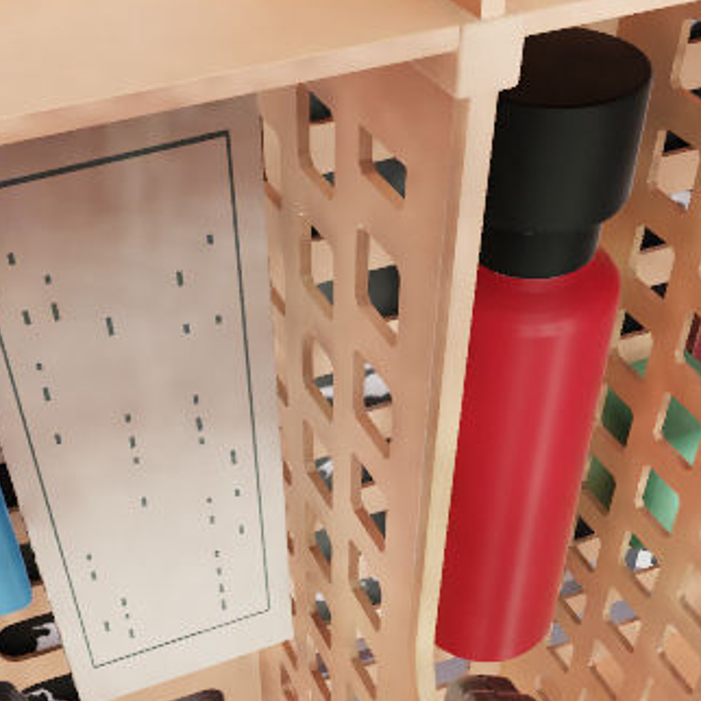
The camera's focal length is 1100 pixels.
[request] Estimate how much forward motion is left before the fingertips come level with the white box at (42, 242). I need it in mm. Tell me briefly.
[reply] Still 43 millimetres.
[request] which way to nudge the arm for the white box, left or right
Tell me briefly.
[reply] Left for the white box.
